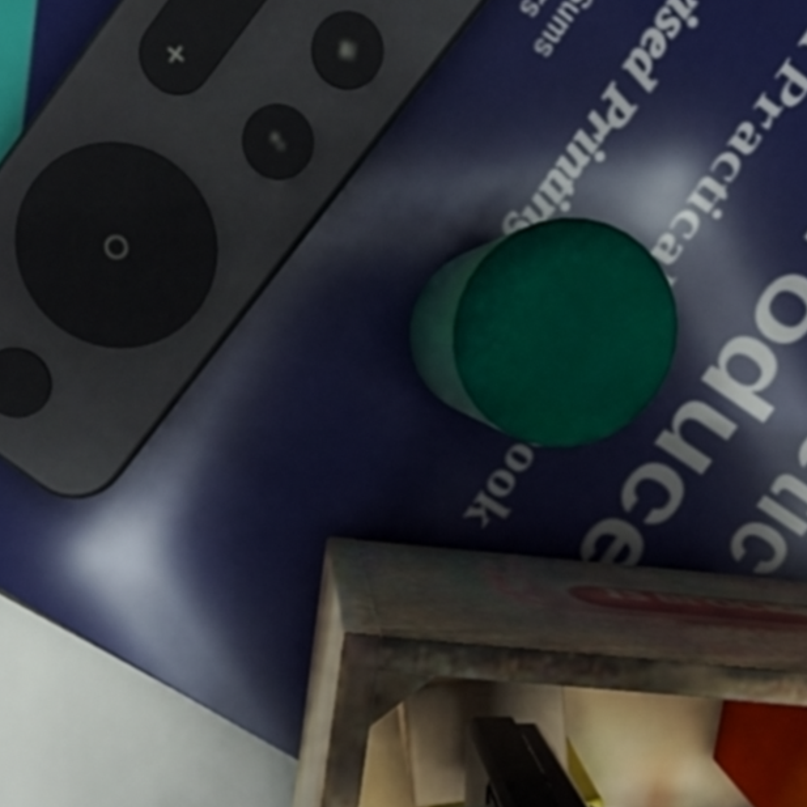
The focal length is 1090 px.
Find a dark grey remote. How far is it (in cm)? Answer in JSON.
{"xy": [183, 98], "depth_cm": 17.9}
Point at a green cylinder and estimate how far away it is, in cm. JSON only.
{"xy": [598, 298], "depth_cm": 14.4}
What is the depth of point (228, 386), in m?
0.20
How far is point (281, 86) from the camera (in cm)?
18.0
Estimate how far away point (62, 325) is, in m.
0.18
